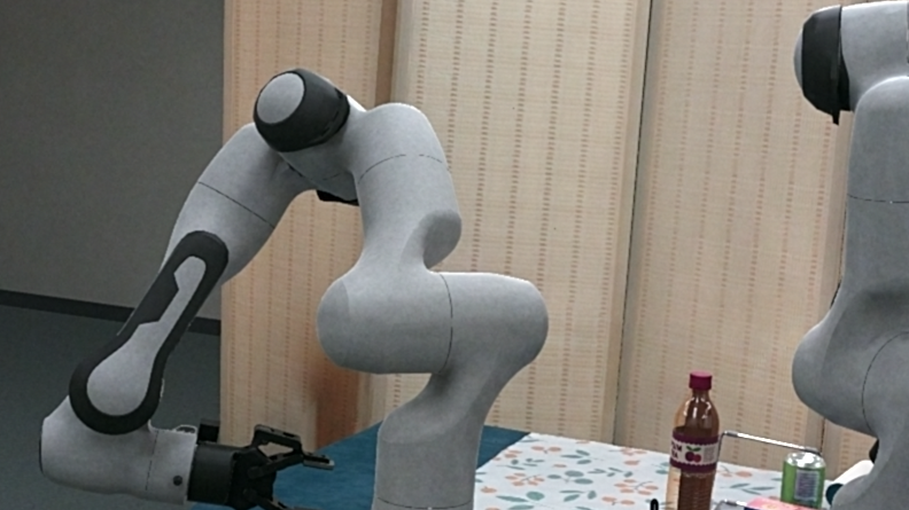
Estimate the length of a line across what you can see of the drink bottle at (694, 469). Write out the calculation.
True span ≈ 6.2 cm
Edge pixels: (669, 467), (714, 472)
Span in the image = √((714 − 669)² + (472 − 467)²) = 45 px
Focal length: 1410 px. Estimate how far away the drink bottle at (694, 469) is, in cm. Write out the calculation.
Depth = focal length × true span ÷ span in the image = 1410 × 6.2 ÷ 45 = 194.3 cm
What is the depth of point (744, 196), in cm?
258.7
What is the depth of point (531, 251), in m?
2.77
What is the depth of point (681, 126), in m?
2.69
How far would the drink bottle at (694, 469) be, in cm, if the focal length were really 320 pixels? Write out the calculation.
Depth = focal length × true span ÷ span in the image = 320 × 6.2 ÷ 45 = 44.1 cm
